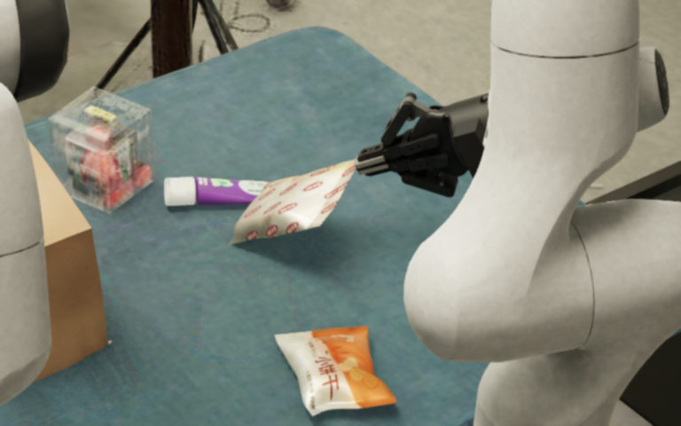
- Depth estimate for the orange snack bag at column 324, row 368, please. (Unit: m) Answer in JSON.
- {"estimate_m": 1.71}
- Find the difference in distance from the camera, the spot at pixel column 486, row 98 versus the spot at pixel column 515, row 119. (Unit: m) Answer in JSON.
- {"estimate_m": 0.52}
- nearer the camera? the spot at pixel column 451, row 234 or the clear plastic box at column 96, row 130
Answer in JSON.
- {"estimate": "spot at pixel column 451, row 234"}
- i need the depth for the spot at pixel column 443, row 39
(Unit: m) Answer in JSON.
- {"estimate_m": 3.81}
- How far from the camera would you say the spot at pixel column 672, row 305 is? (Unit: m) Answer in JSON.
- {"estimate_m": 1.32}
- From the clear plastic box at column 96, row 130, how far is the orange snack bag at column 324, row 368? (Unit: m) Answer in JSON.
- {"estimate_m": 0.41}
